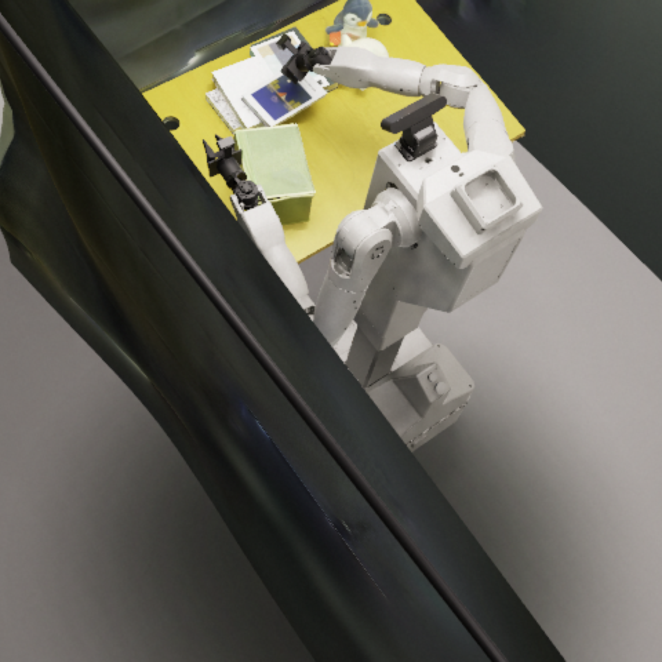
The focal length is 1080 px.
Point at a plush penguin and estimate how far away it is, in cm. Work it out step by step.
Position in the image: (353, 17)
Endpoints: (325, 30), (372, 13)
Span in pixels = √((372 - 325)² + (30 - 13)²) = 50 px
Actual span ≈ 16.9 cm
Depth = focal length · actual span / span in pixels = 1080 · 16.9 / 50 = 365.0 cm
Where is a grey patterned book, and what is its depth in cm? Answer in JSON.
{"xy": [224, 116], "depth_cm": 351.6}
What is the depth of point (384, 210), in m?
2.690
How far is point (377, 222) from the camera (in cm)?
267.6
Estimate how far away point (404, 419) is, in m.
3.544
